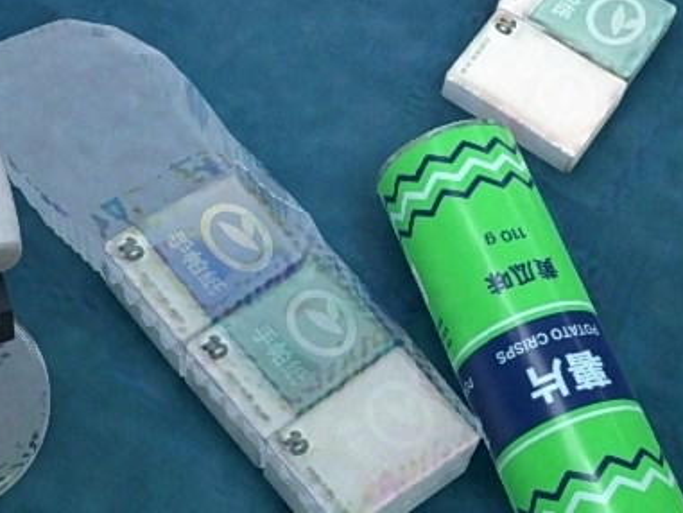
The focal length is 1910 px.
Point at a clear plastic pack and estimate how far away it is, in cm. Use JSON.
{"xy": [241, 321], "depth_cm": 81.4}
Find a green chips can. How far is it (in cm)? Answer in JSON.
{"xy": [488, 214], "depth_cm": 82.1}
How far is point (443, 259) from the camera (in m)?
0.821
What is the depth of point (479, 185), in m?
0.828
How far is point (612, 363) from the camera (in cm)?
79.7
